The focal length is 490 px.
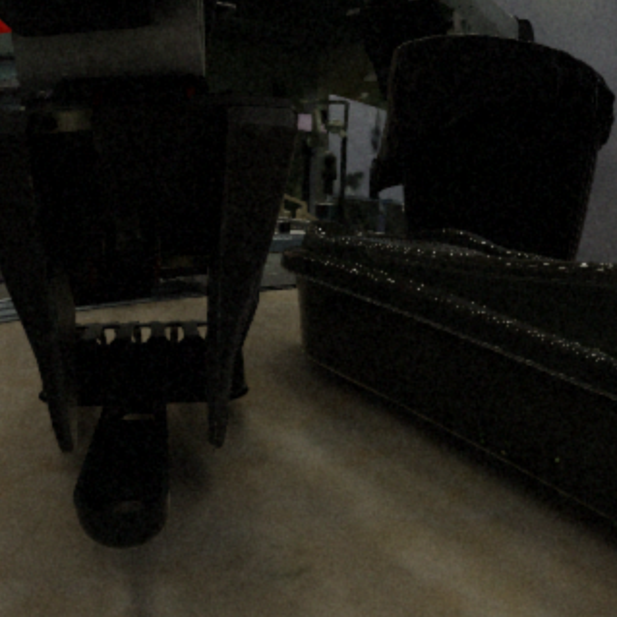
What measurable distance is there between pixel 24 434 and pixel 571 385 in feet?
0.76

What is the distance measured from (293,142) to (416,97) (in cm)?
36.3

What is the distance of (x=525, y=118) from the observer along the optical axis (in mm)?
414

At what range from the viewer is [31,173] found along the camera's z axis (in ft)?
0.43

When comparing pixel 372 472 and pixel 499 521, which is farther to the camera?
pixel 372 472

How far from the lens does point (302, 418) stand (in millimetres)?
233

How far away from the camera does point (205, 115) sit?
143 millimetres

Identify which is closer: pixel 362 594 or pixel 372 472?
pixel 362 594

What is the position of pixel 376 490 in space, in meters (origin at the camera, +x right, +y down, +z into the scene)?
(0.028, 0.068, 0.179)

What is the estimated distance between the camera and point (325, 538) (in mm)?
148

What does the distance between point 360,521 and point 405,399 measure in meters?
0.10

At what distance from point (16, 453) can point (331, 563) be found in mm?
137

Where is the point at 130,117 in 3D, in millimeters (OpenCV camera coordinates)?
(-51, -61, 137)

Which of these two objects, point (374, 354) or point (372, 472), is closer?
point (372, 472)

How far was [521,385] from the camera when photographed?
0.611 ft

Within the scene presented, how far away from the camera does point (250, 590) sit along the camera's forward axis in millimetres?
121

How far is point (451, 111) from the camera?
0.43 m

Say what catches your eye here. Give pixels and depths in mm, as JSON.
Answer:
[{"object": "slotted litter scoop", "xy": [149, 387], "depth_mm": 198}, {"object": "lined trash bin", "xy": [525, 103], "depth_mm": 409}, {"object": "litter box", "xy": [587, 368], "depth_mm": 153}]
